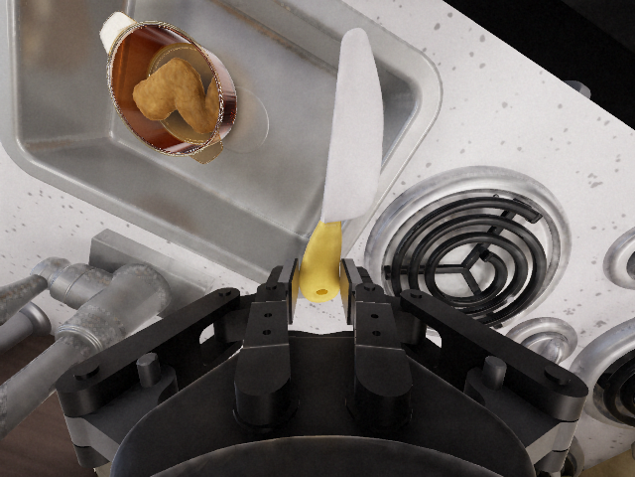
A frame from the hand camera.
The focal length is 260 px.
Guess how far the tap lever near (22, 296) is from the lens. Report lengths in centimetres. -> 16.3
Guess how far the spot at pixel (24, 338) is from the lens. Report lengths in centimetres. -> 25.7
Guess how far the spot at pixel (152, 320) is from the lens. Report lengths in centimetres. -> 25.0
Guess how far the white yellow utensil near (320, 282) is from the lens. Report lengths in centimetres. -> 15.8
